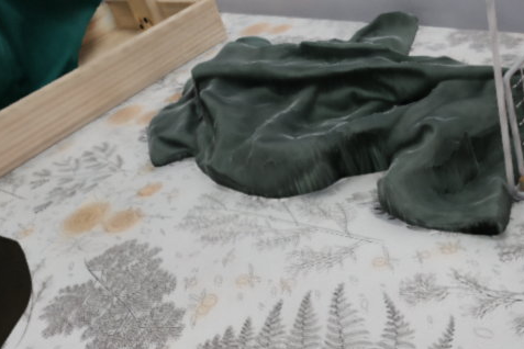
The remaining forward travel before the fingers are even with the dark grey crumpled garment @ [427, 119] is thirty centimetres.
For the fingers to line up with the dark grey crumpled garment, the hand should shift seven centimetres to the right.
